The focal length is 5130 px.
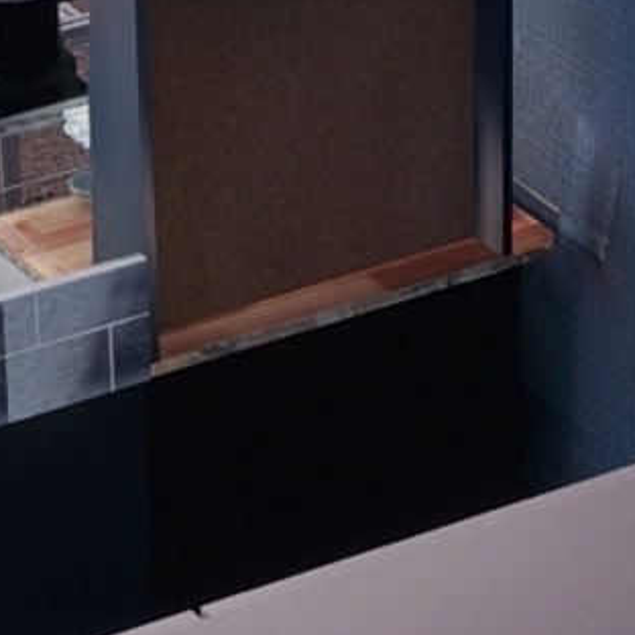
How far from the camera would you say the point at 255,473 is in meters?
4.143

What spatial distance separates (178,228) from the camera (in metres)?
4.040

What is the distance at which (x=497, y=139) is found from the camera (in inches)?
162.64

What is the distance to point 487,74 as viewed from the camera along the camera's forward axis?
411.7 centimetres

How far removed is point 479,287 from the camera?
418.8 centimetres

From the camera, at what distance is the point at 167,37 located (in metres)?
3.958

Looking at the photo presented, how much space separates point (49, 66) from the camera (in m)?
4.423

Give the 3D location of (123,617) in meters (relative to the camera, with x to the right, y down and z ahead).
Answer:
(-0.156, 0.241, 4.132)

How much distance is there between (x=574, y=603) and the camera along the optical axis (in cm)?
333.7

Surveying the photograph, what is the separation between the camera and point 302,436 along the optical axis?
415.3 centimetres

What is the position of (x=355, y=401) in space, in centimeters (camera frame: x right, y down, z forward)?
(3.1, 6.8, 416.8)
